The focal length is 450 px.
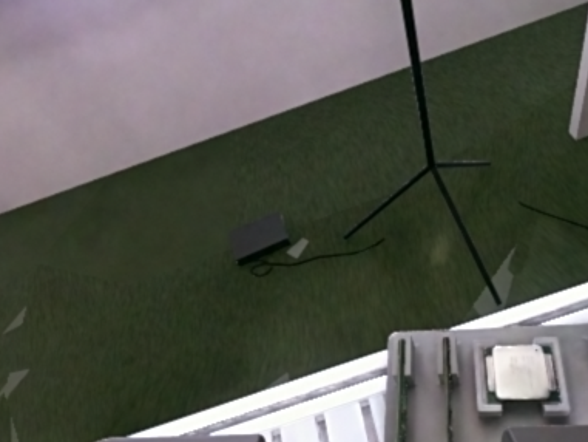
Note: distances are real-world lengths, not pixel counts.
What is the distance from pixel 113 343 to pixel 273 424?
56.71 inches

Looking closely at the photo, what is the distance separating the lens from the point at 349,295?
1425 millimetres

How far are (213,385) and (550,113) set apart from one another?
5.043 ft

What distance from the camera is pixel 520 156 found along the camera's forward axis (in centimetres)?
154.0

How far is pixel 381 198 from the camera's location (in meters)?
1.65

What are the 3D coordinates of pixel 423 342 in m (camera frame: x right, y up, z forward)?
(0.114, -0.107, 0.366)

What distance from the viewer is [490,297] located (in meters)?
1.23

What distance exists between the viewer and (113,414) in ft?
4.80

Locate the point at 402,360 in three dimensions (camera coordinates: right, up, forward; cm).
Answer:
(8.8, -11.4, 33.8)

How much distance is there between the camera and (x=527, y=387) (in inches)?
11.60

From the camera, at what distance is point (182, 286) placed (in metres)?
1.72

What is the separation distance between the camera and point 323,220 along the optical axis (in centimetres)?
168.7

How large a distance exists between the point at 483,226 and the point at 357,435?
1.22m

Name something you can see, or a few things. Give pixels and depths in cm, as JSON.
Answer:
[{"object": "dark grey rectangular slab", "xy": [266, 231], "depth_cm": 169.8}, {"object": "silver processor", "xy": [503, 370], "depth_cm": 30.9}]
